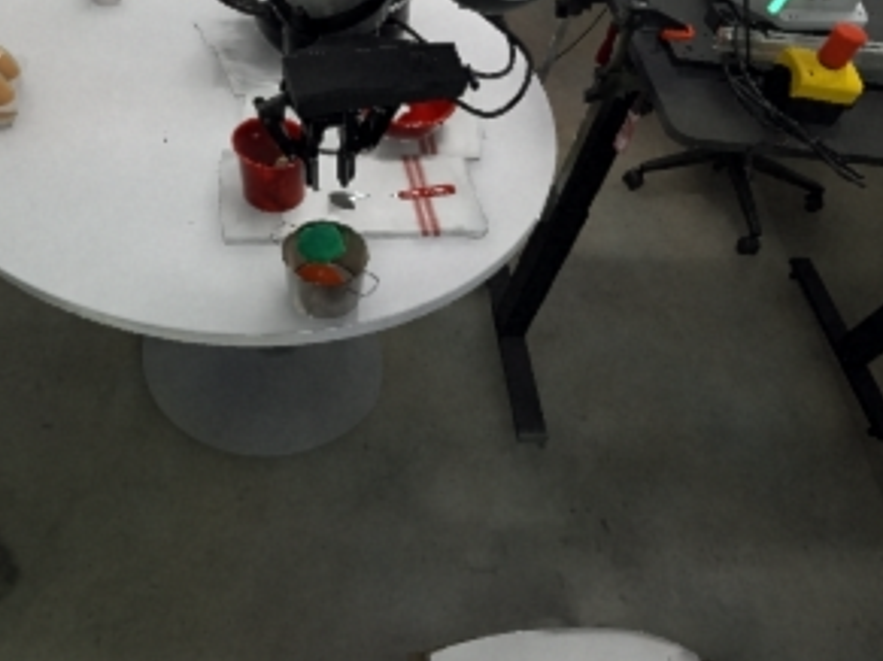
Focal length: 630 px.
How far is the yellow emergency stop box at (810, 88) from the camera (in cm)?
72.6
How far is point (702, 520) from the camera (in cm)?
145.3
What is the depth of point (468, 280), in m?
0.788
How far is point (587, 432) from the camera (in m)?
1.521
